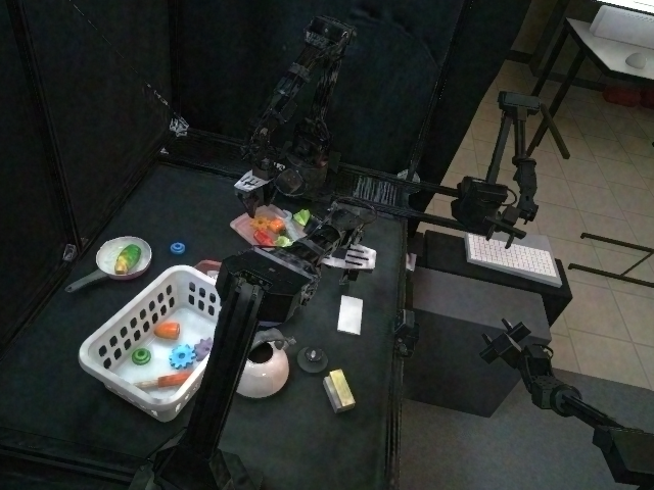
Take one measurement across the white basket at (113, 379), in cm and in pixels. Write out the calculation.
Actual size ~ 27.7 cm
Edges: (117, 394), (211, 277)
Size in pixels = sqrt((211 - 117)**2 + (394 - 277)**2) = 150 px
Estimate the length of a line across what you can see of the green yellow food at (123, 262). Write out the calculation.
Actual size ~ 7.6 cm
Edges: (115, 271), (138, 248)
Size in pixels = sqrt((138 - 115)**2 + (271 - 248)**2) = 33 px
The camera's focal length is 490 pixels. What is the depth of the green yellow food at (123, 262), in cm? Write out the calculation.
Distance = focal length * actual size / size in pixels = 490 * 7.6 / 33 = 112.8 cm
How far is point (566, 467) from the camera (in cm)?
174.4
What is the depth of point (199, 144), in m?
1.510
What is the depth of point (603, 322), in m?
2.334
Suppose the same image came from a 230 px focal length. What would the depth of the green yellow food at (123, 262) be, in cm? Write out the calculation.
Distance = focal length * actual size / size in pixels = 230 * 7.6 / 33 = 53.0 cm
